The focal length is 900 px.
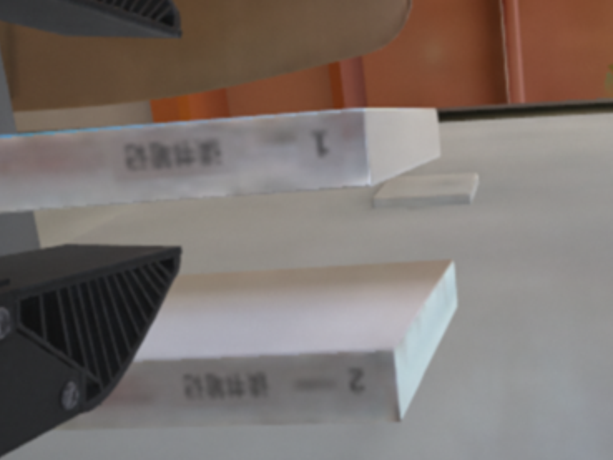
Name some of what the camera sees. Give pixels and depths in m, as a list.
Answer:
- white book (243, 165): 0.265 m

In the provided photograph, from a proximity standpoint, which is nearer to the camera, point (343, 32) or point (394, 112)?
point (394, 112)

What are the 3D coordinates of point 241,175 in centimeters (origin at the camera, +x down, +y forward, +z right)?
(-1.6, 26.6, -1.8)

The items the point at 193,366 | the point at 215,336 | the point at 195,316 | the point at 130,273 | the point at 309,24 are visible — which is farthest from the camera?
the point at 309,24

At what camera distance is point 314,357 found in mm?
286

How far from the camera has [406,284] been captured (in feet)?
1.235

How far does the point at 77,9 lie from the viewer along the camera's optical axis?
0.520 feet

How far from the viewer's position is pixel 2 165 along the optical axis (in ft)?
0.937

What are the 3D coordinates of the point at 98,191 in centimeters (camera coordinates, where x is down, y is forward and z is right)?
(-1.1, 27.9, -6.1)

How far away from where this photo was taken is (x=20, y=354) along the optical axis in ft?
0.468

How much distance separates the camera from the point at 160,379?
30.1 centimetres

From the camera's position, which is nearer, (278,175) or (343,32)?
(278,175)

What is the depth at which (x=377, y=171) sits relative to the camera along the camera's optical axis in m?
0.265

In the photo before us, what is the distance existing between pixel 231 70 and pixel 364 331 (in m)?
0.718

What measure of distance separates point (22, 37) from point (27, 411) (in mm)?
904

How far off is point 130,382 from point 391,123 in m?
0.119

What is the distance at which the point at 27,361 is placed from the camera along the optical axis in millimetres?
144

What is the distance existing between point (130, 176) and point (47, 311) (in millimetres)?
126
